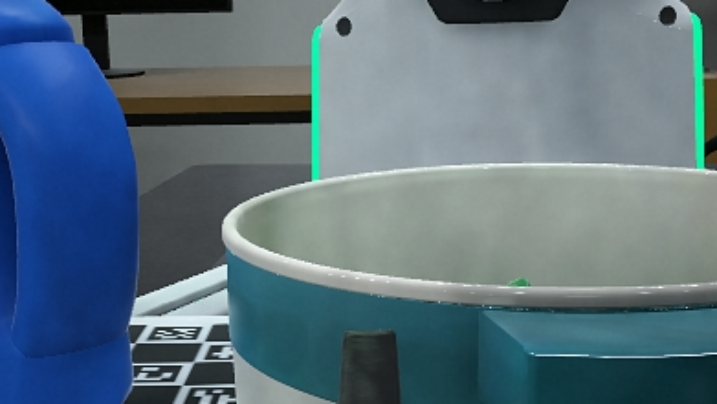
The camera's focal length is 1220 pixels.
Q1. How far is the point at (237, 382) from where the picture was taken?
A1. about 22.1 centimetres

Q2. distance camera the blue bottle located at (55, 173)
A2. about 23.7 centimetres

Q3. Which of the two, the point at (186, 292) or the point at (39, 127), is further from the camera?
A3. the point at (186, 292)

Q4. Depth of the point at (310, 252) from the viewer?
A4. about 26.7 centimetres

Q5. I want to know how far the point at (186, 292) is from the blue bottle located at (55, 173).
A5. about 21.0 centimetres

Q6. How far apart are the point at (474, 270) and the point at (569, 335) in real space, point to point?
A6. about 13.3 centimetres

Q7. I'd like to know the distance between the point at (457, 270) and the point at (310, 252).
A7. about 4.2 centimetres

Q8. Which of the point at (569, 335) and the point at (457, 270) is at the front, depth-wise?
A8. the point at (569, 335)

